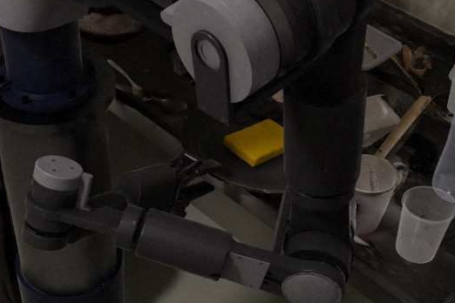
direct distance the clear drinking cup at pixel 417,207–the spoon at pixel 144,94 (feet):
1.7
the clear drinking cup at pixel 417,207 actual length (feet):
0.4
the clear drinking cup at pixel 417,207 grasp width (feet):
0.2
